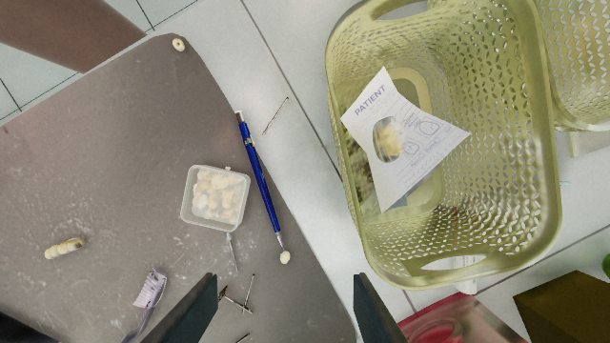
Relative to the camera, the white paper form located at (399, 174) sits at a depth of 18.0cm.
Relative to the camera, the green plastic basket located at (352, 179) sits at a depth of 10.8cm.
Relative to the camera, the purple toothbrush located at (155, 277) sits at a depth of 18.8cm.
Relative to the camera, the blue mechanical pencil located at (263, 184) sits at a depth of 18.2cm.
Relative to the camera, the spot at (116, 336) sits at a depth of 20.5cm.
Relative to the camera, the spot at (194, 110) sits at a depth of 18.7cm.
